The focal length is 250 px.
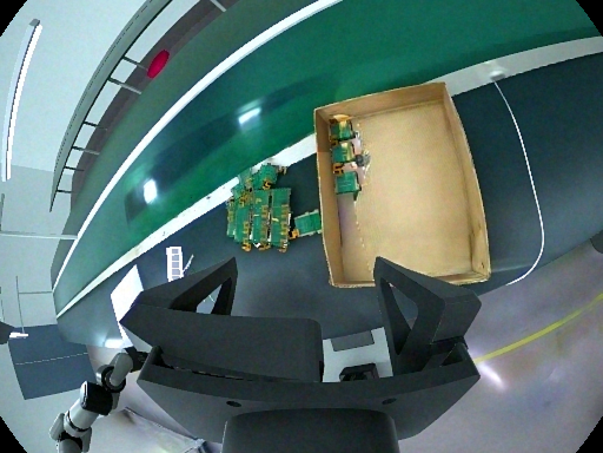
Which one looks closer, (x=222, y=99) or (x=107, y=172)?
(x=222, y=99)

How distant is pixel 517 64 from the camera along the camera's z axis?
0.324 meters

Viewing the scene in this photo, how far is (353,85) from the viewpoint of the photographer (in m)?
0.521

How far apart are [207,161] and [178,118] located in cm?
32.1

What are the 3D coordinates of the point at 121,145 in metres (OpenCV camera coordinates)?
(-1.036, -0.465, 1.096)

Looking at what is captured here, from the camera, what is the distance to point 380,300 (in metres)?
0.137

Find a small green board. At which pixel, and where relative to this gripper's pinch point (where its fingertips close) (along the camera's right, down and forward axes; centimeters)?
[284, 196], offset (-4.2, -9.3, 40.0)

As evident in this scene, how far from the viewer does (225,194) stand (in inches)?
26.03

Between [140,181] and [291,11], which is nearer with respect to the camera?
[291,11]

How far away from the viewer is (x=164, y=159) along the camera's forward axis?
850mm

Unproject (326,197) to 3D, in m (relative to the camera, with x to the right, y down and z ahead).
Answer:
(0.048, -0.055, 0.464)

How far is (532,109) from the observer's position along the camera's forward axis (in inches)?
12.57

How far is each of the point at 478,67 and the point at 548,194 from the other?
31.8 cm

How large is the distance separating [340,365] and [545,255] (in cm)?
97.9

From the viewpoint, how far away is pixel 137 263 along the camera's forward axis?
894mm

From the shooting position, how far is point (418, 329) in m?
0.090

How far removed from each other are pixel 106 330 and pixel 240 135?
59.09 inches

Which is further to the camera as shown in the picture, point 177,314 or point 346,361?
point 346,361
